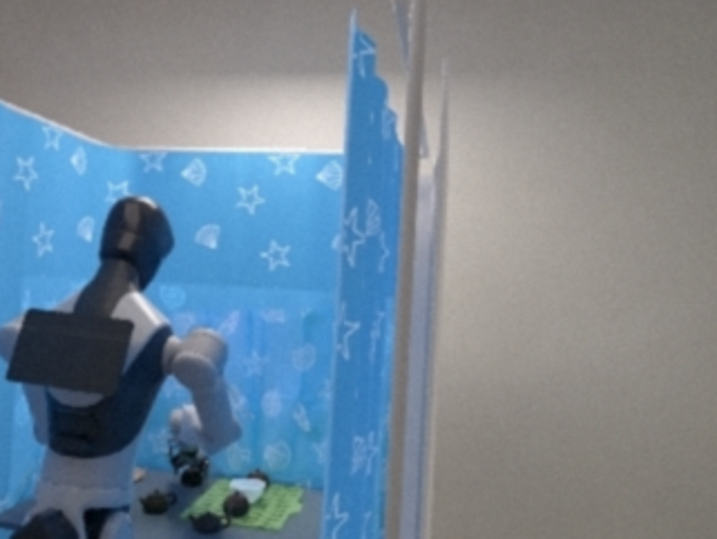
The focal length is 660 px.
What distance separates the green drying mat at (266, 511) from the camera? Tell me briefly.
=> 1.99 m or so.
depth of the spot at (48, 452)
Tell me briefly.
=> It's roughly 1.54 m from the lens.
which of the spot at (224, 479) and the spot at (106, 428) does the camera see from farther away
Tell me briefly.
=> The spot at (224, 479) is the more distant one.
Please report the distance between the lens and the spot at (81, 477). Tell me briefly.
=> I'd say 1.50 m.
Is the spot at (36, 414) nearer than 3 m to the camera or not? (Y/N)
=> Y
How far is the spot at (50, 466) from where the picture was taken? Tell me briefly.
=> Depth: 1.52 m.
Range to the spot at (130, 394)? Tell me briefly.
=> It's roughly 1.54 m from the lens.
